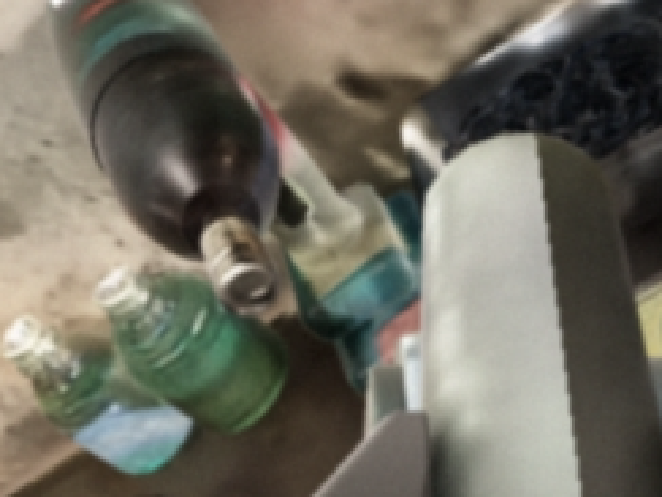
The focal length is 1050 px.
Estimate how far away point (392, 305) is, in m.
0.498
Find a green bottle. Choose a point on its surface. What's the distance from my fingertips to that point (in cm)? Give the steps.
Where the fingertips would meet: at (548, 476), depth: about 8.6 cm
Green bottle: at (215, 365), depth: about 52.1 cm
Forward = object depth - fingertip depth = 52.1 - 8.6 = 43.5 cm
Right of the fingertips: about -10.9 cm
Down from the fingertips: about -0.9 cm
Total distance = sqrt(forward^2 + right^2 + down^2) = sqrt(43.5^2 + (-10.9)^2 + (-0.9)^2) = 44.9 cm
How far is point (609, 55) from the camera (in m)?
0.499
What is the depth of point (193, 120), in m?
0.321
